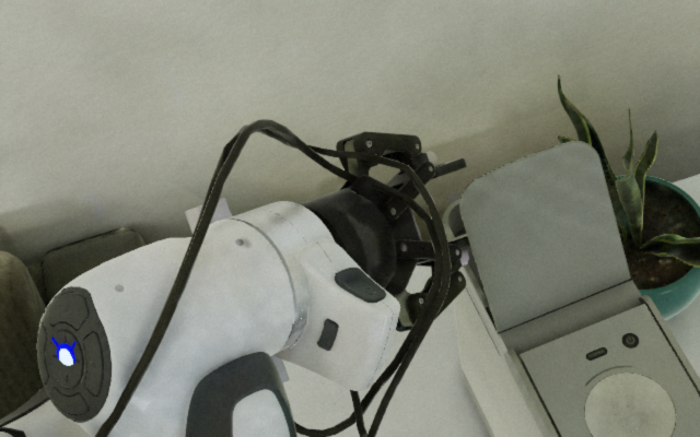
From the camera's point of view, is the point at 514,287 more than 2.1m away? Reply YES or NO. NO
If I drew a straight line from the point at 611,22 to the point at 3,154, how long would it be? approx. 0.68m
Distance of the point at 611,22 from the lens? approx. 1.36m
